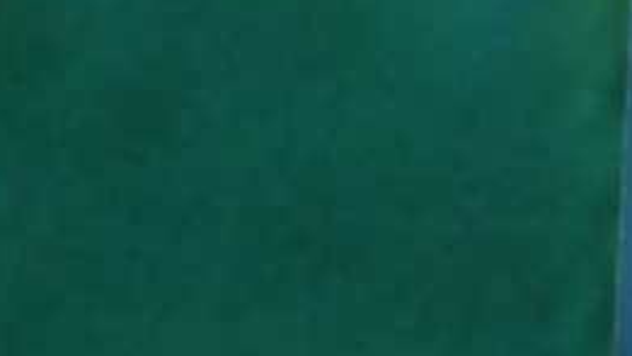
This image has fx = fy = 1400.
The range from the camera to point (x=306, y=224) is 14.1 cm.
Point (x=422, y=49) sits 13.8 cm from the camera.
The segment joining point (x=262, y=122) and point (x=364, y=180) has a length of 1.2 cm.
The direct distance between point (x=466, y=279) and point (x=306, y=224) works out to 1.7 cm.
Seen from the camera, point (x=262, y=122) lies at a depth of 13.9 cm.
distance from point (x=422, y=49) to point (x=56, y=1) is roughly 3.6 cm
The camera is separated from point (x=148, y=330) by 14.3 cm.
